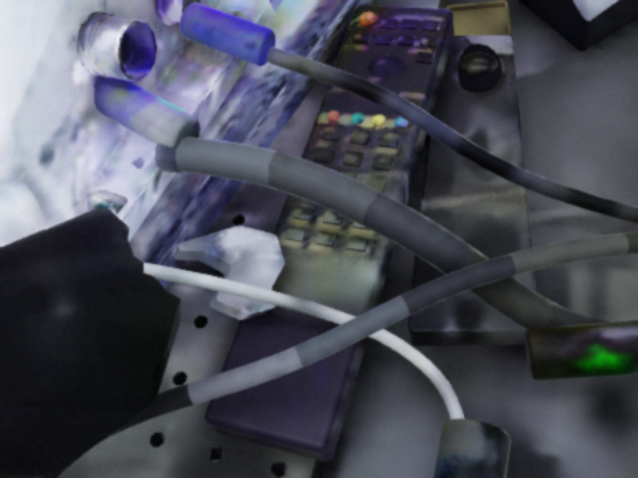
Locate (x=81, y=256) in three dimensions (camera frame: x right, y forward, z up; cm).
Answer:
(-7.2, 23.1, -0.5)

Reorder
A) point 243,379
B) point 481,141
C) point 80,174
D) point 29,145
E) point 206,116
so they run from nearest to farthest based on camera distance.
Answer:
point 243,379, point 29,145, point 80,174, point 206,116, point 481,141

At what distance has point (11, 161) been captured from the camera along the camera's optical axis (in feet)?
0.849

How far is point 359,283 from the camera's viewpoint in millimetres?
294

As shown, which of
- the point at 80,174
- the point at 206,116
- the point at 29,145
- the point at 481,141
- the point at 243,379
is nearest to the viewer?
the point at 243,379

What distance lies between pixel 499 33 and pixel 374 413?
0.202 meters

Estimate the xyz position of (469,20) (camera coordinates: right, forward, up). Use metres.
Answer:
(0.077, 0.392, 0.111)

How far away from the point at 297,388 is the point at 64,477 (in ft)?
0.329

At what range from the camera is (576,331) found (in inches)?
10.15

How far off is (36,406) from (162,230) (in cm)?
11.0

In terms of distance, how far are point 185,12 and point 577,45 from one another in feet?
0.617

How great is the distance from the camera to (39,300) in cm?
22.5

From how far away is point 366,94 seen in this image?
0.285 metres

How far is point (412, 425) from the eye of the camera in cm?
29.3

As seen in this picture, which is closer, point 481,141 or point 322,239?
point 322,239

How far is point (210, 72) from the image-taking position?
31.6 cm

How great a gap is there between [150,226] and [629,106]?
8.62 inches

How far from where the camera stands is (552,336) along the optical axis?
0.258 metres

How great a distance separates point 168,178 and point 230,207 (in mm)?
52

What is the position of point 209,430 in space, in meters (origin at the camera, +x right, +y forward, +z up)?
(-0.042, 0.293, -0.074)

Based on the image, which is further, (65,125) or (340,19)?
(340,19)

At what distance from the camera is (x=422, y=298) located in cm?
24.1
